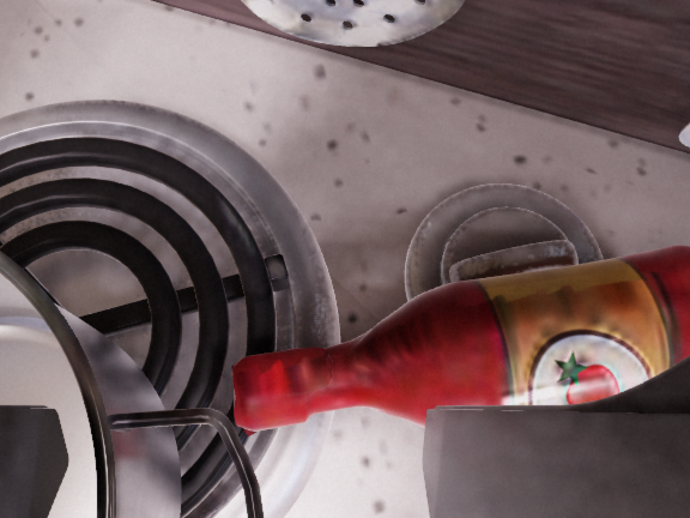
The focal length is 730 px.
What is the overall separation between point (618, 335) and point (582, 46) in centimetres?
7.3

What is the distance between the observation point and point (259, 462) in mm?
174

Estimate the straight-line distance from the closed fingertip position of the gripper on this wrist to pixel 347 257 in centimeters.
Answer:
9.2

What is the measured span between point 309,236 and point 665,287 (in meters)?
0.09

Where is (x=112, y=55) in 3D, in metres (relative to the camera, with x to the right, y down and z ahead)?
(-0.070, -0.061, 0.217)

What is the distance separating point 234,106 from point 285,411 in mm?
96

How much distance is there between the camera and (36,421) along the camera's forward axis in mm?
103

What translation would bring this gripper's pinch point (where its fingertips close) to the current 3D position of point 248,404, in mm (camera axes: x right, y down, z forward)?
(-5, 4, 44)

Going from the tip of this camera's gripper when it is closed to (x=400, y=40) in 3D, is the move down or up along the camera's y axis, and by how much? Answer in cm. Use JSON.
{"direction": "up", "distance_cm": 8.1}

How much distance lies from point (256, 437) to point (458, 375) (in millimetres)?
57

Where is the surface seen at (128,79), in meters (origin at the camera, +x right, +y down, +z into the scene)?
(-0.064, -0.053, 0.215)

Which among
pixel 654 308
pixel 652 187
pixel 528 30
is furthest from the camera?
pixel 652 187

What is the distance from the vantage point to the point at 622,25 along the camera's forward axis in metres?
0.17

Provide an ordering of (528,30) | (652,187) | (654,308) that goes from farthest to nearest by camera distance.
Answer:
1. (652,187)
2. (528,30)
3. (654,308)

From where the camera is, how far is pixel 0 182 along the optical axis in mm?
188

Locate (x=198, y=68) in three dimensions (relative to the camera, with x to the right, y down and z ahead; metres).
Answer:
(-0.043, -0.056, 0.216)

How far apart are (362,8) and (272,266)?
0.218ft

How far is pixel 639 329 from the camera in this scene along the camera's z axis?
155 millimetres

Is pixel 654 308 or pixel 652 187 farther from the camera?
pixel 652 187

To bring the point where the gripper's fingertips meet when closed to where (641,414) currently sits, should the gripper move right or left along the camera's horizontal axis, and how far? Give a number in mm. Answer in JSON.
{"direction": "right", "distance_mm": 32}

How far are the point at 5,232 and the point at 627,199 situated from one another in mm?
170

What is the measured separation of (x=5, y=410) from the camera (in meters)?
0.09

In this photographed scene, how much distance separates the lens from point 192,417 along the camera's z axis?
0.11 meters

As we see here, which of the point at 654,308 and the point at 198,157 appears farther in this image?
the point at 198,157

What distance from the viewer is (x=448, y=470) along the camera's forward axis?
3.66 inches

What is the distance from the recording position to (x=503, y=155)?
20.9 cm
